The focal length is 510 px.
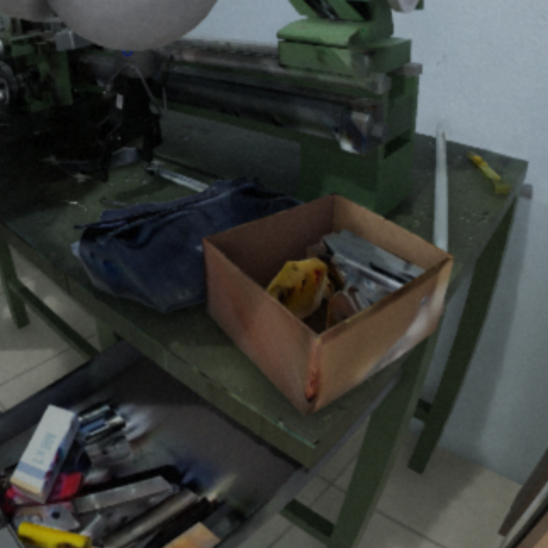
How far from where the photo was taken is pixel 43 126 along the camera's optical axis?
0.911 m

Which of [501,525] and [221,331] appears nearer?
[221,331]

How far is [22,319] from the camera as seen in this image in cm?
155.9

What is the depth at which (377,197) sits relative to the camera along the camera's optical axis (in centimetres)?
58.2

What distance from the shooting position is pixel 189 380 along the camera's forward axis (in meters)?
0.425

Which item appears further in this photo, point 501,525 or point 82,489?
point 501,525

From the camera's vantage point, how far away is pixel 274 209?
1.721 feet

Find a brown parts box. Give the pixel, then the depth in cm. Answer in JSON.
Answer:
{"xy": [292, 343], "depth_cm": 35.3}

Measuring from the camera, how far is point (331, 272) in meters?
0.456

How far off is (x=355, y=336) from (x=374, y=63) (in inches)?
11.99

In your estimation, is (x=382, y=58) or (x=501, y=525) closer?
(x=382, y=58)

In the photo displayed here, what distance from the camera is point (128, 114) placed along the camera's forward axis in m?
0.571

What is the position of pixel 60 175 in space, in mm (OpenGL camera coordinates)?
(-321, 143, -712)

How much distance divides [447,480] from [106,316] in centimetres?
103.3

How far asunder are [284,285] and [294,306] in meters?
0.026

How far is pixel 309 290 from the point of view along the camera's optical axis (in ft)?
1.443

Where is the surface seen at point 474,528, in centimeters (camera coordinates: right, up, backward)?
(48.3, -60.4, -105.8)

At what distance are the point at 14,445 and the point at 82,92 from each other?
924 mm
